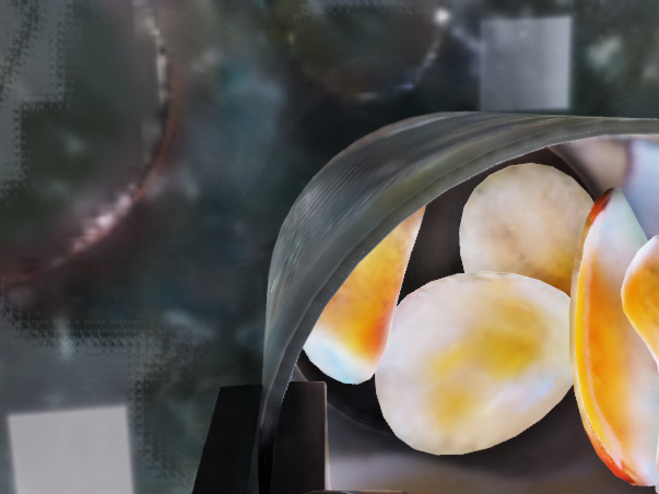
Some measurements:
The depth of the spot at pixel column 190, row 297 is twenty-five centimetres.
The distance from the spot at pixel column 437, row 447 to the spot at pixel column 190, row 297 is seven centimetres.
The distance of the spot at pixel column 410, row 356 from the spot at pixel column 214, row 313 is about five centimetres.
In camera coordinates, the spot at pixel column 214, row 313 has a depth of twenty-five centimetres.
